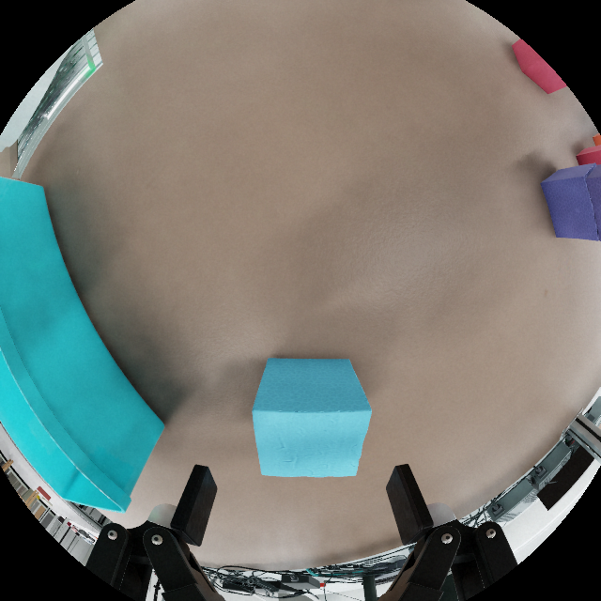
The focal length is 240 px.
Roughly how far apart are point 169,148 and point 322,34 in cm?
16.1

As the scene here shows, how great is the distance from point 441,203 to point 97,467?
0.306 m

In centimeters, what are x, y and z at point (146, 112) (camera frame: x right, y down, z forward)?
(-12.7, -15.5, 12.1)

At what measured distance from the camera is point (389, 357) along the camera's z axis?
0.164 metres

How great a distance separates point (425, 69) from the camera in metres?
0.110

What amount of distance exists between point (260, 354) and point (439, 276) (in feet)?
0.465

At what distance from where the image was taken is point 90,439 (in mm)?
99

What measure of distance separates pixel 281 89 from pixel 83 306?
24.9cm

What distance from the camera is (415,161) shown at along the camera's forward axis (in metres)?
0.132

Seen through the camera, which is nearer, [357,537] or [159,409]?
[159,409]

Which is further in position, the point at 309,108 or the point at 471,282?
the point at 471,282

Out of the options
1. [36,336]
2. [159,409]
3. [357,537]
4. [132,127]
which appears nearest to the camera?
[36,336]

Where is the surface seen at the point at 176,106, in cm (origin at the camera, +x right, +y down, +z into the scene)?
(-9.7, -15.1, 12.1)

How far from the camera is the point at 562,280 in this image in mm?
147

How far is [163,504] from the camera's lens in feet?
0.198

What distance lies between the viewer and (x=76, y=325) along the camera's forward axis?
13.9 centimetres

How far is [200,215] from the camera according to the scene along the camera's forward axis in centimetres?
14.2
